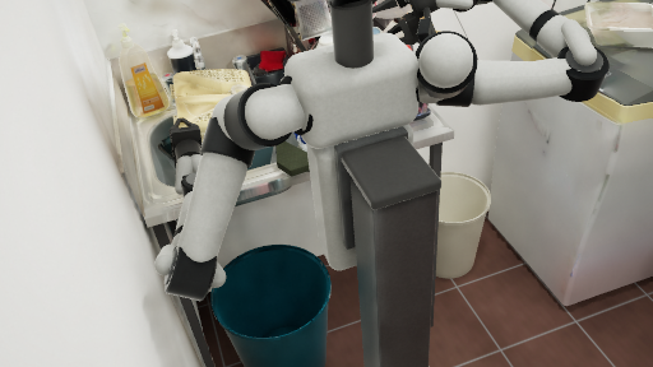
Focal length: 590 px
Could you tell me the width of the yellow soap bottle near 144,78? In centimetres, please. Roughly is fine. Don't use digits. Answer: ten centimetres
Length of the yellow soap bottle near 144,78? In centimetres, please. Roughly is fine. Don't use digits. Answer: twenty centimetres
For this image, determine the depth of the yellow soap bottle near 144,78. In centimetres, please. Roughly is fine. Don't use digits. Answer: one hundred sixty-one centimetres
